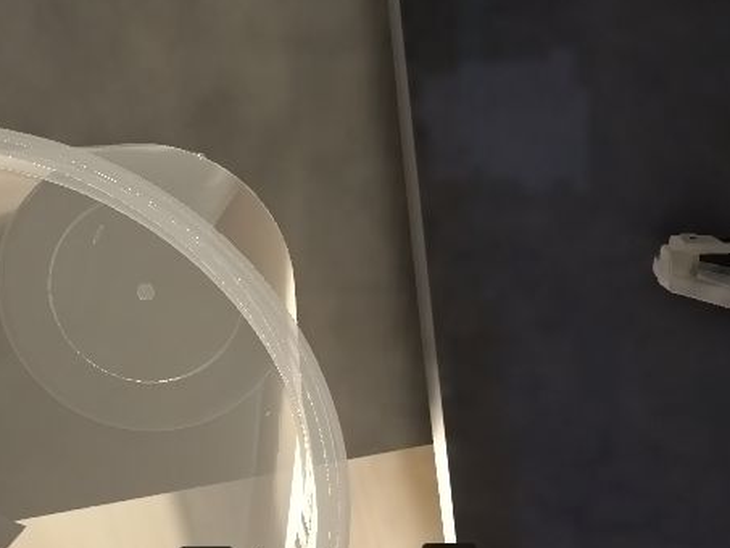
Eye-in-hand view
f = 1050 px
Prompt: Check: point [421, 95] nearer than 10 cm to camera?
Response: No

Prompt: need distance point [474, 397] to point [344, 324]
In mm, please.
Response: Just about 48 mm.

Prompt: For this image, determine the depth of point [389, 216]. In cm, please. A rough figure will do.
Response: Roughly 30 cm from the viewpoint.

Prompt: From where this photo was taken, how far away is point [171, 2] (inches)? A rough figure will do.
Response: Maybe 11 in.

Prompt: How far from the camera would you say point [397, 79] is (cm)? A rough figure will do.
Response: Somewhere near 28 cm.

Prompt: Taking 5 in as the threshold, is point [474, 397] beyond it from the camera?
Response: Yes

